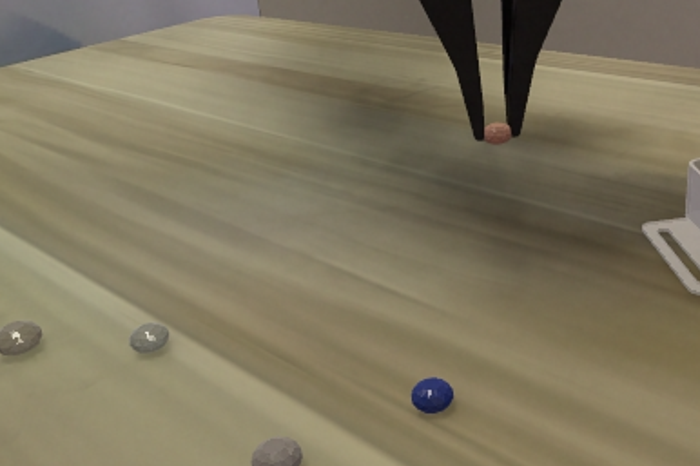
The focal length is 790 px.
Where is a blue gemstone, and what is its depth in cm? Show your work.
Position in the image: (423, 396)
Edge pixels: (412, 395), (452, 395)
Size in the image = 452 - 412 = 40 px
True size ≈ 1.1 cm
Depth = focal length × true size / size in the image = 790 × 1.1 / 40 = 21.7 cm
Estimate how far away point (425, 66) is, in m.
0.522
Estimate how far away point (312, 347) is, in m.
0.238
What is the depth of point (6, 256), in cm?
31.3
